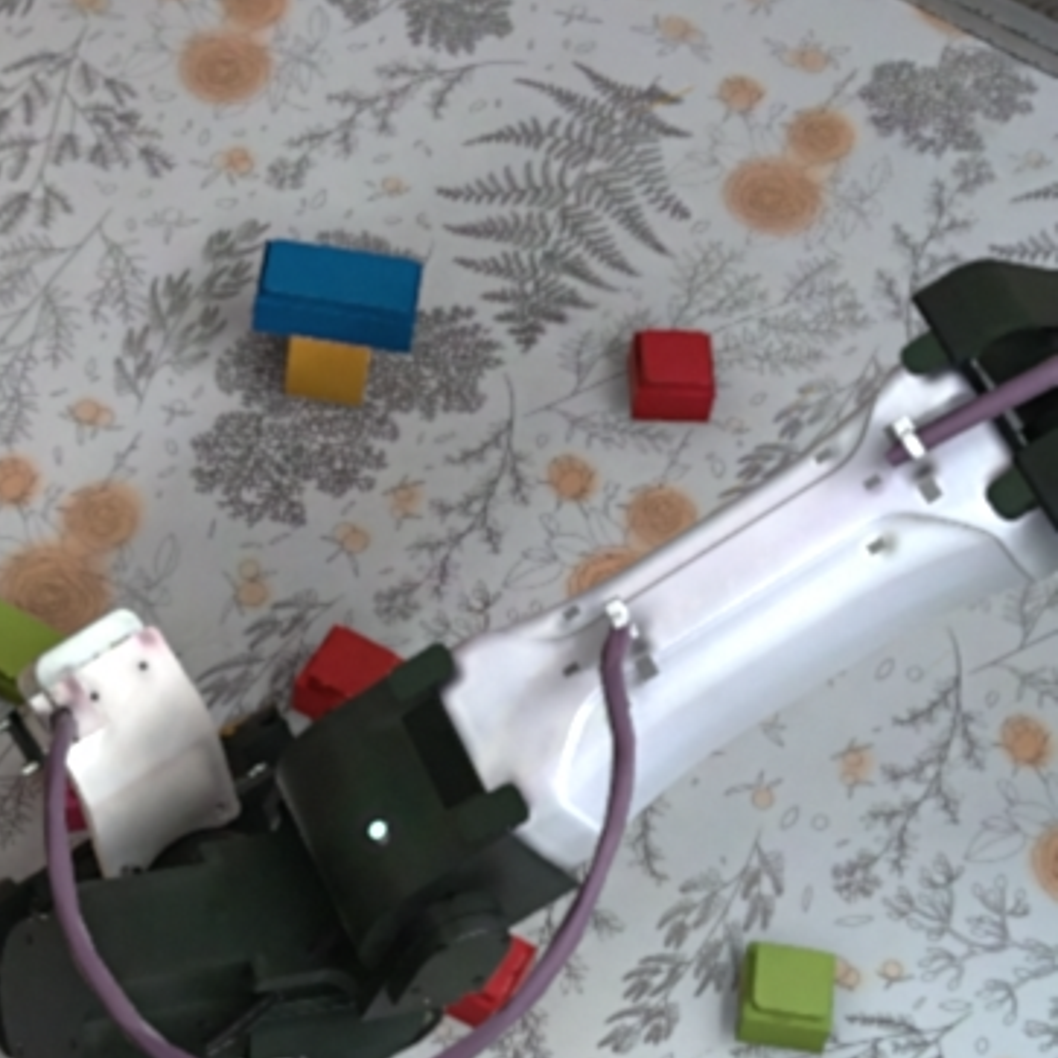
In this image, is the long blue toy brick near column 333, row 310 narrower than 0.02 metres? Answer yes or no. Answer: No
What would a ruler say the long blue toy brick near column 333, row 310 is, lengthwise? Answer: About 0.06 metres
